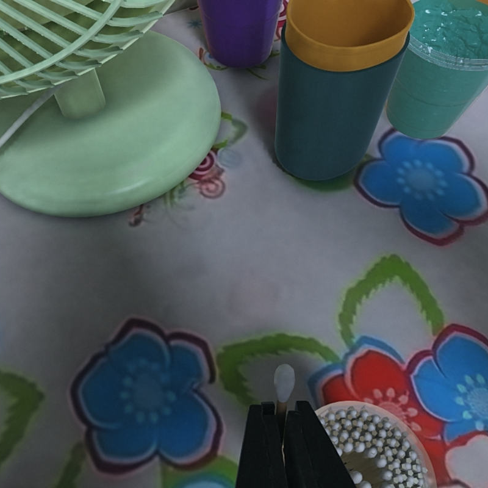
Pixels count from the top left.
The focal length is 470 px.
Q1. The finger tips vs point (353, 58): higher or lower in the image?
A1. lower

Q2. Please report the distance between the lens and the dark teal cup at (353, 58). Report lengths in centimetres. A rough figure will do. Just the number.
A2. 23

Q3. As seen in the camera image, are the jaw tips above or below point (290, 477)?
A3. above

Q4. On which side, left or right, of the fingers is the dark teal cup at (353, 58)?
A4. right

